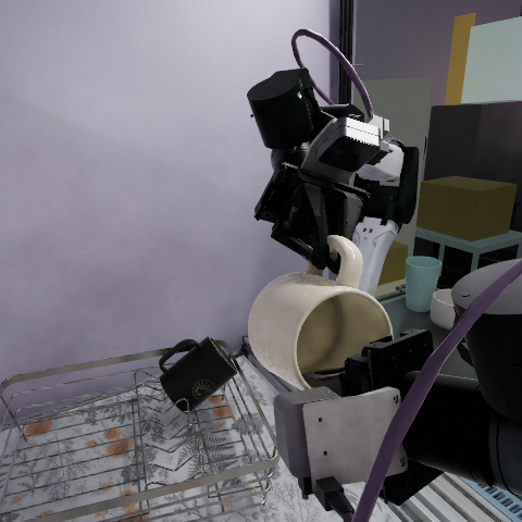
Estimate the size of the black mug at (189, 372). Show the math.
True size ≈ 12.3 cm
Endpoints: (165, 393), (220, 347)
Size in the image = √((220 − 165)² + (393 − 347)²) = 72 px
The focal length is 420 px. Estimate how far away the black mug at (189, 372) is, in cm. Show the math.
Depth = focal length × true size / size in the image = 420 × 12.3 / 72 = 71.8 cm
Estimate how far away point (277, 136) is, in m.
0.445
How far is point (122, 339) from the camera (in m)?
0.893
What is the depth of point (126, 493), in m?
0.625
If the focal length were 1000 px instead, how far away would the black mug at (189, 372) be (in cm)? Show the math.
Depth = focal length × true size / size in the image = 1000 × 12.3 / 72 = 170.8 cm
